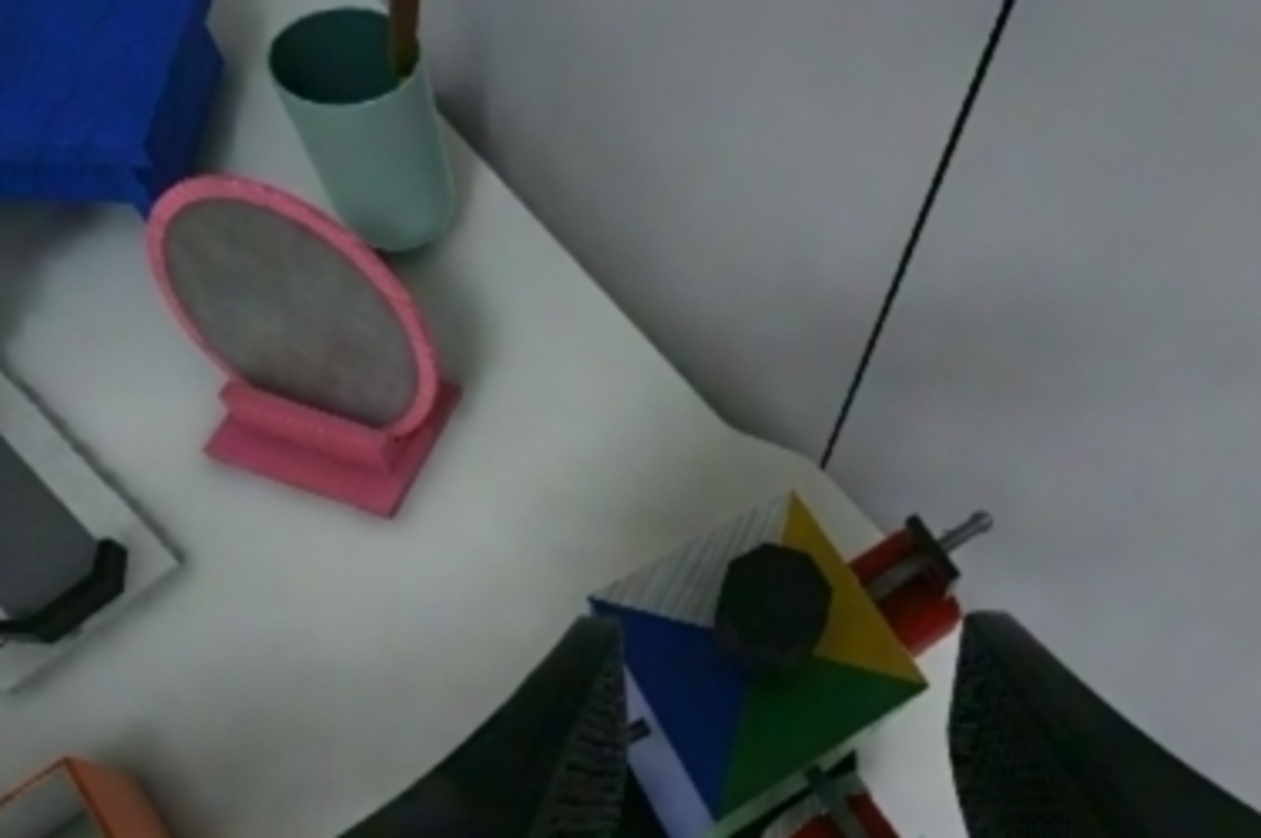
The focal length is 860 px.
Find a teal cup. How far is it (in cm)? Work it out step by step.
Position in the image: (380, 186)
Endpoints: (308, 154), (432, 98)
Apparent size = sqrt((432 - 308)^2 + (154 - 98)^2) = 136 px
True size ≈ 6.8 cm
Distance = focal length * true size / apparent size = 860 * 6.8 / 136 = 43.0 cm
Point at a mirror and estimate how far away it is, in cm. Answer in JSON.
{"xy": [283, 300], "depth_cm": 37.4}
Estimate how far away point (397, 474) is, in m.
0.43
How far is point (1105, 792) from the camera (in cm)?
7.4
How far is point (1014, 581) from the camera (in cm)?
38.1
